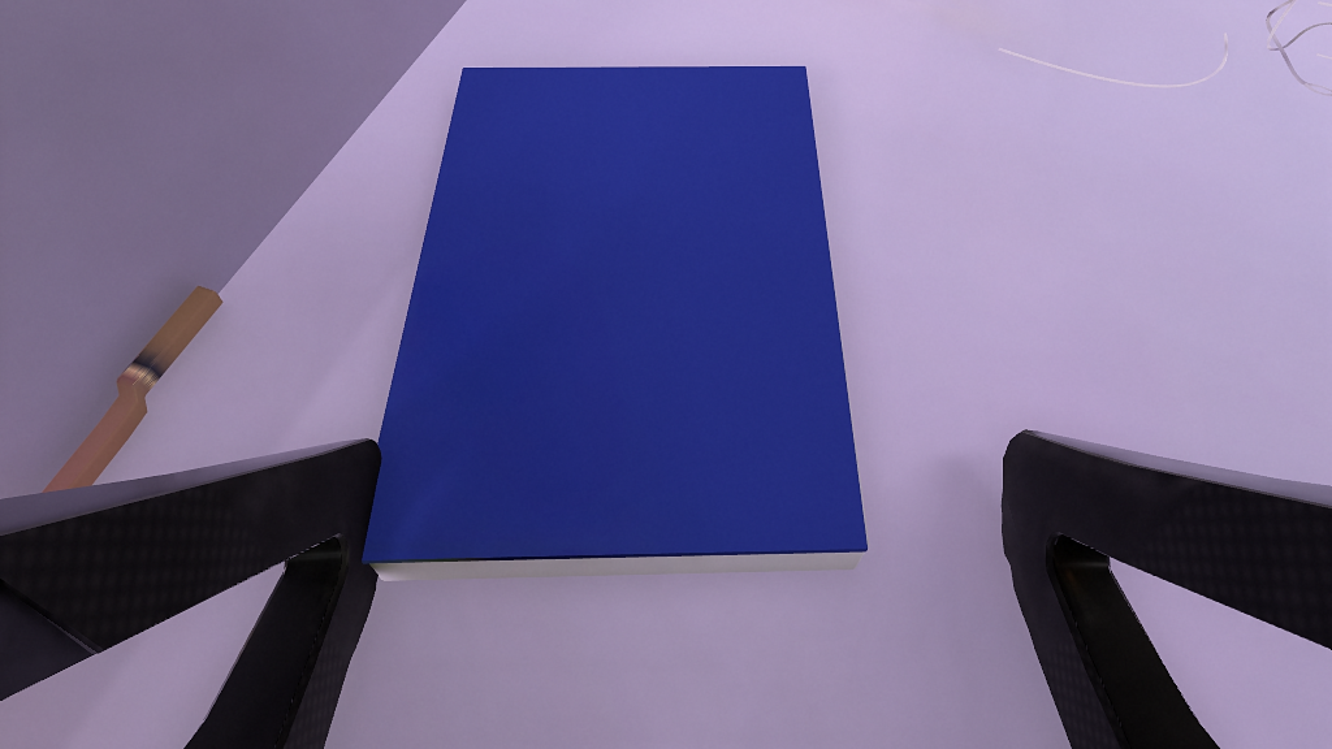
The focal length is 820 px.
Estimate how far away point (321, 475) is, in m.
0.087
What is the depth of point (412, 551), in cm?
9.9
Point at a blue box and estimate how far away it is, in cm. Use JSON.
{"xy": [693, 346], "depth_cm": 11.6}
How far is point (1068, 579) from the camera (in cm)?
9.3
